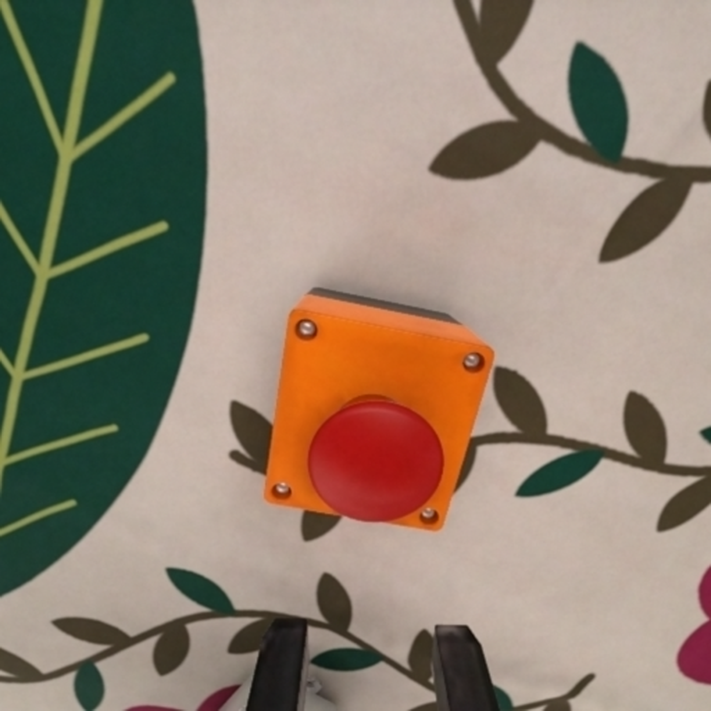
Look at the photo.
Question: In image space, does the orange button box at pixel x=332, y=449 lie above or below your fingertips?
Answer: The orange button box at pixel x=332, y=449 appears above the fingertips in the photo.

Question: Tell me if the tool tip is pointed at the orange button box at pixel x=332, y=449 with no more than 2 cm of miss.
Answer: no

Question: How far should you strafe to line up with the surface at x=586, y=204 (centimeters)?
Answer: Maybe 10 cm right.

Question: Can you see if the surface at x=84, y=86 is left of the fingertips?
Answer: yes

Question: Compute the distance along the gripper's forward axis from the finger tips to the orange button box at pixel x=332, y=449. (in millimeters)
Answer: The orange button box at pixel x=332, y=449 is 26 mm ahead.

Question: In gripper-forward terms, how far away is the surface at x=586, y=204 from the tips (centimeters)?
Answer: It's 12 cm.

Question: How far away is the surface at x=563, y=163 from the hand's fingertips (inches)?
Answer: Something like 8 in.

